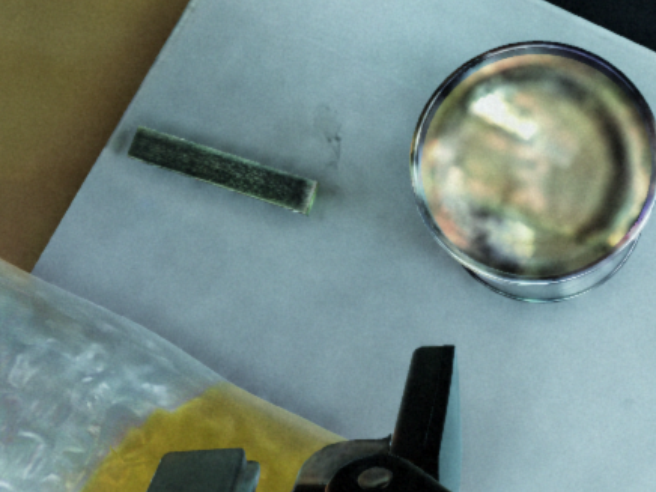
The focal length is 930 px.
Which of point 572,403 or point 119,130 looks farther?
point 119,130

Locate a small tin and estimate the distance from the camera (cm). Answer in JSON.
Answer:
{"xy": [537, 179], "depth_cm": 21.5}

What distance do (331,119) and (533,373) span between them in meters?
0.096

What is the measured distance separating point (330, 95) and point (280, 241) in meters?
0.046

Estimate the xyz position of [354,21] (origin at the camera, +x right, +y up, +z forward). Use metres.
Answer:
(0.009, 0.068, 0.286)

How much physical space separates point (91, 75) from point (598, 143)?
0.598 ft

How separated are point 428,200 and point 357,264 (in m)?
0.058

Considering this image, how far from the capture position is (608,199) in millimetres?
210

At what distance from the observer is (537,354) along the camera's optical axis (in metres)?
0.257

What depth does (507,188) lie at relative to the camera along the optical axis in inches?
8.52

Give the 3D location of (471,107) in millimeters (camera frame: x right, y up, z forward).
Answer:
(35, 33, 221)

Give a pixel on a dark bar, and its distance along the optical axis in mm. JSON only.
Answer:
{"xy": [268, 178], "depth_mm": 280}

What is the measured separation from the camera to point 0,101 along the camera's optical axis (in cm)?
33.0

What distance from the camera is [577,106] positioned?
21.6 centimetres

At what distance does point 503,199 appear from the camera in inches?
8.52

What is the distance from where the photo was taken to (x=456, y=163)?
220 mm

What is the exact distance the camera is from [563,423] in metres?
0.253
